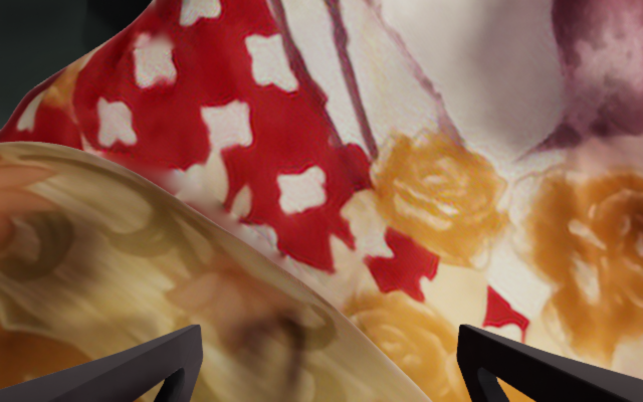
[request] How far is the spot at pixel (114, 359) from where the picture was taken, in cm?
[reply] Close to 7.3 cm.
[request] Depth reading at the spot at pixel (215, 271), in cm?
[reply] The camera is 18.7 cm from the spot at pixel (215, 271).
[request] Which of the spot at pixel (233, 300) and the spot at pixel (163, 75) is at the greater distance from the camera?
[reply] It would be the spot at pixel (163, 75).
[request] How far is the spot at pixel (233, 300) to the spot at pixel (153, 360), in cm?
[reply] Close to 10.2 cm.
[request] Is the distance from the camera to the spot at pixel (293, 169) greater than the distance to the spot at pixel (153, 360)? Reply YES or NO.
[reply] YES
